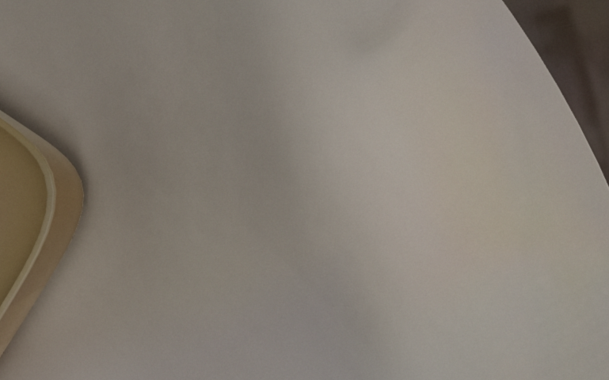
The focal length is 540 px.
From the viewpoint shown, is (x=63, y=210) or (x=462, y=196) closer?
(x=63, y=210)

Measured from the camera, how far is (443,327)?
0.255 metres

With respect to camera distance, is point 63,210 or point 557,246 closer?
point 63,210

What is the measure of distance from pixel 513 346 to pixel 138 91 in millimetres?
216

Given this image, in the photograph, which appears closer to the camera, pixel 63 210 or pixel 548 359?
pixel 63 210

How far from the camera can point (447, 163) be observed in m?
0.255

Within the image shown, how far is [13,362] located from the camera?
0.857 ft

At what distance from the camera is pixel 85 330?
260mm

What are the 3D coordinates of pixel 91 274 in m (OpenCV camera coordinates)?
(-0.104, 0.041, 0.260)

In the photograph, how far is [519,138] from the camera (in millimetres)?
254

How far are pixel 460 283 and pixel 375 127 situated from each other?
0.277 feet

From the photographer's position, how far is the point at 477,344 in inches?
10.04

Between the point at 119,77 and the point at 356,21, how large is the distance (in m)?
0.116

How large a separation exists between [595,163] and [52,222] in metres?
0.241

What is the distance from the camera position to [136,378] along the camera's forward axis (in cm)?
26.0

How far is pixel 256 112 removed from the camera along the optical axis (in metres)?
0.257

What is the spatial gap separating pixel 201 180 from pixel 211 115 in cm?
3.2

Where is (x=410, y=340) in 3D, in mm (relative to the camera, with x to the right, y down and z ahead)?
(51, 72, 256)

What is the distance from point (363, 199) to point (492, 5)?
0.107 meters

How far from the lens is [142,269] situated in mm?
259

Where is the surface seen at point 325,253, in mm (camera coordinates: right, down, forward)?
(10, 31, 257)
